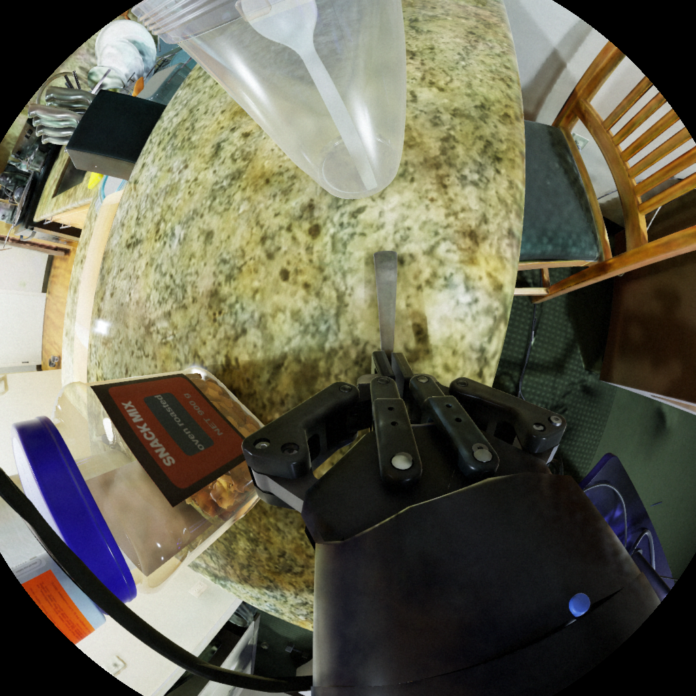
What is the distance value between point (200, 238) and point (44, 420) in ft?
0.69

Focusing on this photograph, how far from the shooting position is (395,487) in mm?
70

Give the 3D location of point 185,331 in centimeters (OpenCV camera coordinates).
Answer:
(-15.5, -1.6, 23.3)

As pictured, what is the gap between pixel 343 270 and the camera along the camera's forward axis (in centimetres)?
19.7

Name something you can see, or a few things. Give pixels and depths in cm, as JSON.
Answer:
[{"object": "metal spoon", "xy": [383, 264], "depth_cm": 17.7}, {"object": "wooden chair", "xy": [555, 205], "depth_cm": 42.3}]

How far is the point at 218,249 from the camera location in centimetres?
22.2

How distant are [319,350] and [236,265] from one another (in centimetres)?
10.5

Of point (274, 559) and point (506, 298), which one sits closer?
point (506, 298)

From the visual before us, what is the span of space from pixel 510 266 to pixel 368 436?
16.1cm

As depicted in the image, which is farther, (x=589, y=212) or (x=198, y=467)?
(x=589, y=212)

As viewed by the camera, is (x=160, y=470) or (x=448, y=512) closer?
(x=448, y=512)

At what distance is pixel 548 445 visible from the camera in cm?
8.3

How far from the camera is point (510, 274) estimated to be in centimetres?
17.1

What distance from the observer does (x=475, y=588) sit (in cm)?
2.5

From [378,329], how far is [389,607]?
173 millimetres

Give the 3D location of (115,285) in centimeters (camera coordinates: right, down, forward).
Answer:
(-30.1, -8.0, 26.5)

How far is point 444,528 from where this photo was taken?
0.118 feet

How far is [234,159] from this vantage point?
0.22 metres
